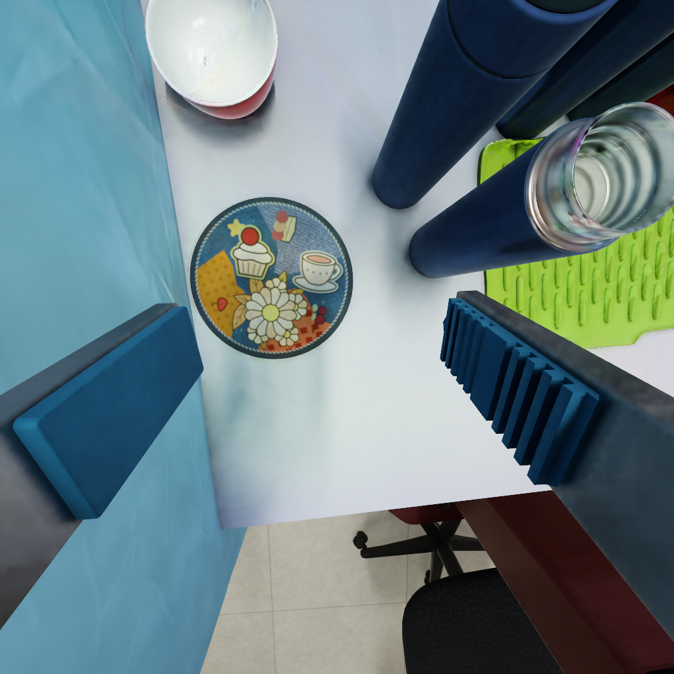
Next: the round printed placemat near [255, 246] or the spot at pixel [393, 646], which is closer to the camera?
the round printed placemat near [255, 246]
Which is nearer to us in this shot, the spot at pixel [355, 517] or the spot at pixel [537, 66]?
the spot at pixel [537, 66]
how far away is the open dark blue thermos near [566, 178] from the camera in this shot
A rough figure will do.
5in
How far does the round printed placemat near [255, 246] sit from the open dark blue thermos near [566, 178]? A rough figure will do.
11in
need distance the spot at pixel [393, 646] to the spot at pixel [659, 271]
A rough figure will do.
71in
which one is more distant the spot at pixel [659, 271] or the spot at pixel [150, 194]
the spot at pixel [659, 271]
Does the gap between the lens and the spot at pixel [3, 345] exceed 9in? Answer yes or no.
no
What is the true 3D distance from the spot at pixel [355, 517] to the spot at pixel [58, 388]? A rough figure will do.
54in
